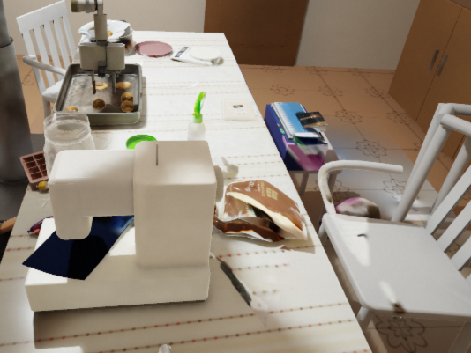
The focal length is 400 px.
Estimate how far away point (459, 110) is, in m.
1.85
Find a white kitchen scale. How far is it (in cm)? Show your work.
Location: (204, 58)
Edge pixels: (171, 56), (219, 56)
Size in the image = 219 - 171 = 48 px
True size ≈ 22.7 cm
Depth = focal length × true size / size in the image = 400 × 22.7 / 48 = 189.2 cm
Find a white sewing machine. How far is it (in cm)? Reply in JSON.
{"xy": [180, 207], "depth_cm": 71.3}
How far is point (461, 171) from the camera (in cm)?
202.3
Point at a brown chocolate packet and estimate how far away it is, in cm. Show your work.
Location: (260, 207)
Edge pixels: (224, 195), (301, 216)
Size in the image = √((301 - 224)² + (216 - 195)²) = 80 px
True size ≈ 20.0 cm
Depth = focal length × true size / size in the image = 400 × 20.0 / 80 = 100.0 cm
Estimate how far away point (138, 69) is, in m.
1.66
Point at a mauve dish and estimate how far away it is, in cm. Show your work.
Location: (153, 50)
Edge pixels: (134, 47), (171, 51)
Size in the image = √((171 - 134)² + (51 - 47)²) = 37 px
True size ≈ 18.3 cm
Depth = focal length × true size / size in the image = 400 × 18.3 / 37 = 197.8 cm
